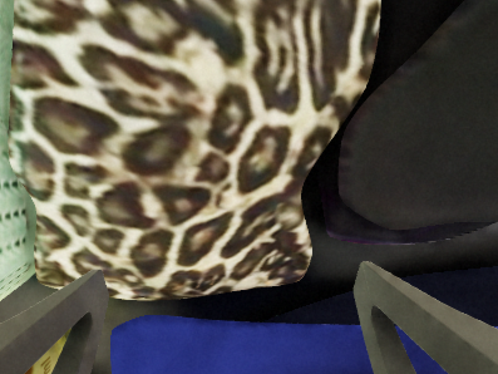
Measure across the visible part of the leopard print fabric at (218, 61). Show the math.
Real size ≈ 15.5 cm
Endpoints: (12, 57), (372, 65)
Apparent size = √((372 − 12)² + (65 − 57)²) = 360 px
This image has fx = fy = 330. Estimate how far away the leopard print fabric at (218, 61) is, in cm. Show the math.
Depth = focal length × real size / apparent size = 330 × 15.5 / 360 = 14.2 cm
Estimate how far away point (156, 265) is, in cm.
17.2
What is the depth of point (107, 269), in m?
0.184
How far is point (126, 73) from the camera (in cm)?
13.6
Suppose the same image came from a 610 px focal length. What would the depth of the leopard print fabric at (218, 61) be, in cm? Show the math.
Depth = focal length × real size / apparent size = 610 × 15.5 / 360 = 26.3 cm
